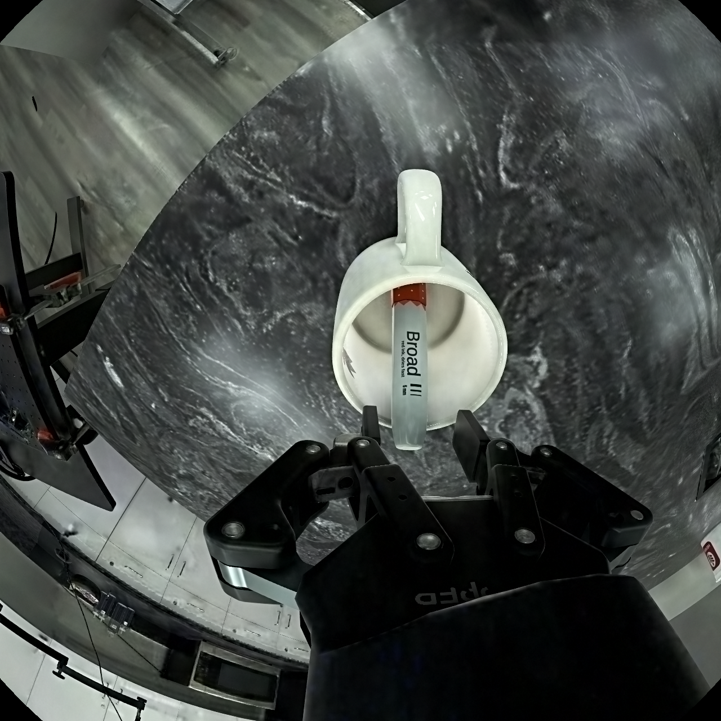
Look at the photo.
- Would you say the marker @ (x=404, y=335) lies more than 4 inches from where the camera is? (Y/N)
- Y
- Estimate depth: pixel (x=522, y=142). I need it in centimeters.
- 18.8 centimeters
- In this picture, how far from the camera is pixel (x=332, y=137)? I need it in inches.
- 7.7 inches
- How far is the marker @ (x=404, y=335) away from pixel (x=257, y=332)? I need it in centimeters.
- 14.0 centimeters
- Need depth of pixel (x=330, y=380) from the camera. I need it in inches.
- 11.4 inches
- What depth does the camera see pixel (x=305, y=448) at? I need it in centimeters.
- 11.5 centimeters
